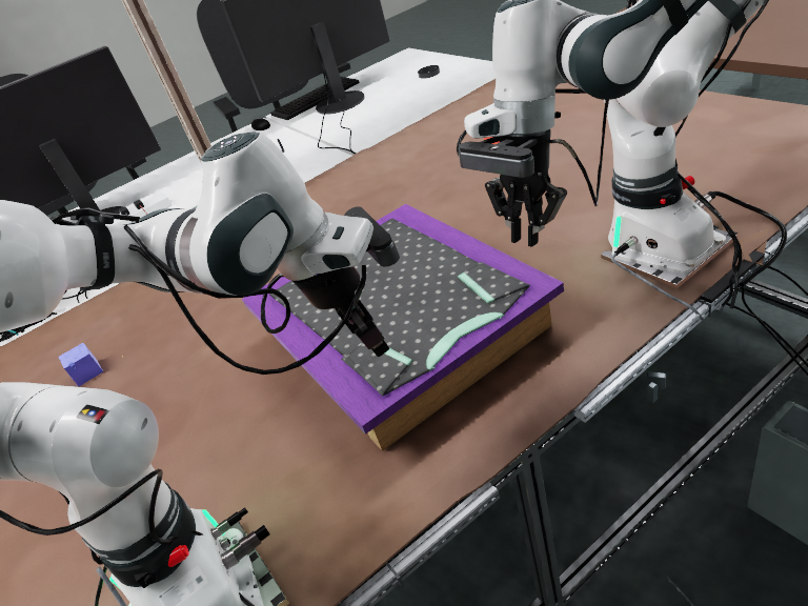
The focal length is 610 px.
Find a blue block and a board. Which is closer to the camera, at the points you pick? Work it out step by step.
Blue block: pixel (80, 365), depth: about 133.9 cm
Board: pixel (524, 326), depth: about 109.7 cm
Compare the depths: 109.7 < 133.9
Closer: board
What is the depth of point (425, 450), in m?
0.992
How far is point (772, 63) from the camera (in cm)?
176.3
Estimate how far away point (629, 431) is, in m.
1.800
